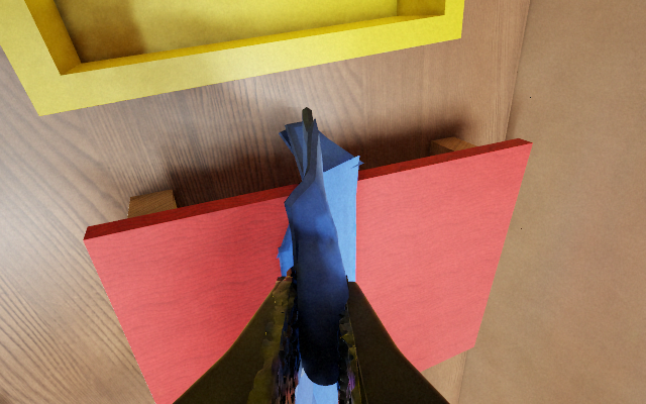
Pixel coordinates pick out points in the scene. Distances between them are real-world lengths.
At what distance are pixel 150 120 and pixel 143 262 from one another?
138 mm

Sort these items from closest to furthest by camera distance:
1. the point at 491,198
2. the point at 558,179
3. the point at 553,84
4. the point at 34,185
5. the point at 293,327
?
the point at 293,327
the point at 34,185
the point at 491,198
the point at 553,84
the point at 558,179

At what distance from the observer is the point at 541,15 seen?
43.2 centimetres

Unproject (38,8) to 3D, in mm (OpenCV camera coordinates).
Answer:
(-183, -124, 217)

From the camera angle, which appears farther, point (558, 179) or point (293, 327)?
point (558, 179)

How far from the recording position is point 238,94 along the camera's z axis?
1.127ft

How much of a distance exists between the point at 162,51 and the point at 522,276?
627 mm

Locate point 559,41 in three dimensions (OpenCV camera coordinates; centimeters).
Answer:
(29.6, -20.0, 42.2)

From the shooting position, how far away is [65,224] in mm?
331

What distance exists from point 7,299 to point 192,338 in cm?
19.7

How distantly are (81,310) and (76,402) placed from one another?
14.8 cm

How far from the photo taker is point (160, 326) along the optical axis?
0.30 m

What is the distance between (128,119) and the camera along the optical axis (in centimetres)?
31.4

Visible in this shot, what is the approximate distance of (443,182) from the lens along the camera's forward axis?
0.37 meters

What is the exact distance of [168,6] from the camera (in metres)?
0.28

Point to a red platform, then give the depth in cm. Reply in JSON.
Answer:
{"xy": [449, 208], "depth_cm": 38.9}

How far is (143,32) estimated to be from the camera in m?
0.29

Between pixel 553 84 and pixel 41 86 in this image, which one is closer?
pixel 41 86
